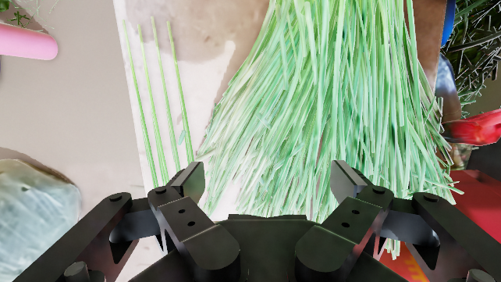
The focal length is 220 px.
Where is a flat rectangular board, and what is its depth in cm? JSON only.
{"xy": [222, 3], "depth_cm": 28.4}
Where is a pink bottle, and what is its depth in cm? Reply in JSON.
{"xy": [15, 44], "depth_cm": 51.9}
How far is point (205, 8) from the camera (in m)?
0.287
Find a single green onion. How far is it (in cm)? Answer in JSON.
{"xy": [177, 168], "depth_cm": 34.0}
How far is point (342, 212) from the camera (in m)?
0.075
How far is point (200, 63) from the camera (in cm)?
30.3
